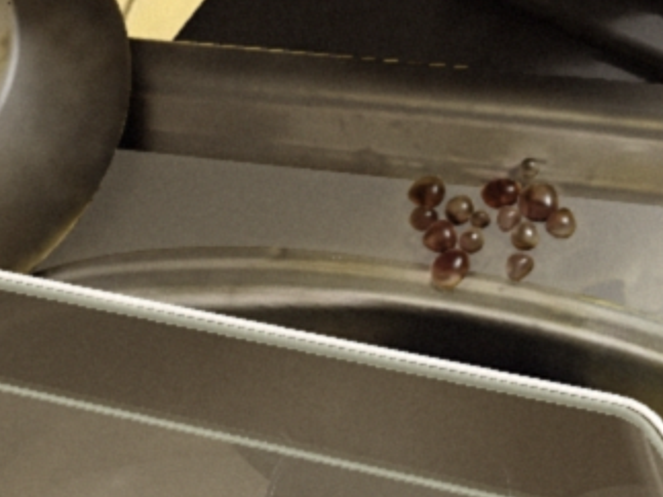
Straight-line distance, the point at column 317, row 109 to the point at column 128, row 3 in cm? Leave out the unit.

115.6

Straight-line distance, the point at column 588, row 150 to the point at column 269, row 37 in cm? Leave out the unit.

75.5

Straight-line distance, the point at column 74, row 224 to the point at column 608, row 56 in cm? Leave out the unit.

66.7

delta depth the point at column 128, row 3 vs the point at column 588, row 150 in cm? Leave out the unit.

117.4

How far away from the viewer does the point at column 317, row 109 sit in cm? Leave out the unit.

88.4

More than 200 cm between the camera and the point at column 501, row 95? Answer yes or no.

No.

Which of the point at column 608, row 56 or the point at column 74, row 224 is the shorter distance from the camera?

point at column 74, row 224

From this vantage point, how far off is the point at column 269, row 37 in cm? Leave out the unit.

157.0

